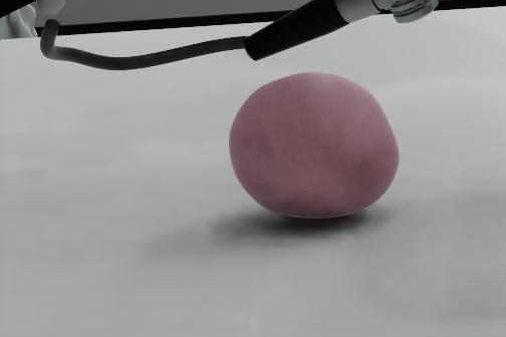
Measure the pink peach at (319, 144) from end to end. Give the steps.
Physical span ≈ 6.5 cm
Edge pixels: (235, 173), (388, 122)
Span in the image = sqrt((388 - 235)^2 + (173 - 122)^2) = 161 px
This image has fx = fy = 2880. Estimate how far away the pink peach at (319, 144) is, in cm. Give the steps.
Depth = focal length * physical span / span in the image = 2880 * 6.5 / 161 = 116.3 cm
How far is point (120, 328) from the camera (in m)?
1.03
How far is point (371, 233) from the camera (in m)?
1.14
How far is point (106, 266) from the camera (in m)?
1.12
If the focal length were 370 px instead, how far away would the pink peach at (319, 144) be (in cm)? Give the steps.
Depth = focal length * physical span / span in the image = 370 * 6.5 / 161 = 14.9 cm
